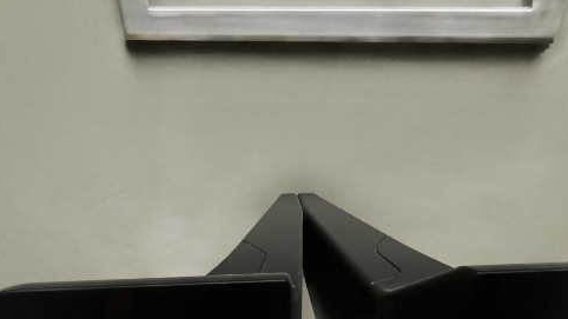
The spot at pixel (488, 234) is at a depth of 0.115 meters.
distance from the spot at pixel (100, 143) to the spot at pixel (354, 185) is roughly 0.066 meters
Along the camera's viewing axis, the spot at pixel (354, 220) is 0.084 meters out.
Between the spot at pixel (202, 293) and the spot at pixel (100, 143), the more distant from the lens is the spot at pixel (100, 143).
